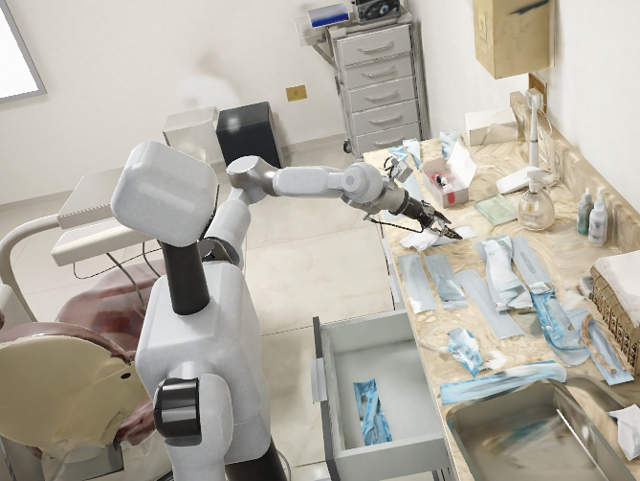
[request] Would you say the blue pouch located at (376, 421) sits under 3 m away from the camera? (Y/N)
[reply] Y
[request] Camera distance of the green glass slab located at (495, 203)? Use m.
[reply] ~1.66 m
[request] Work out how much farther the point at (303, 246) lies from the camera than the white box located at (484, 126) does. Use m.
[reply] ~1.51 m
[request] What distance separates the point at (513, 127) from the camera? Use m.
[reply] ~1.93 m
[request] Can you tell if the point at (89, 453) is more than 1.3 m away from the camera? (Y/N)
[reply] Y
[request] Looking at this photo, what's the depth of the point at (604, 387)? Use m.
[reply] ~1.12 m
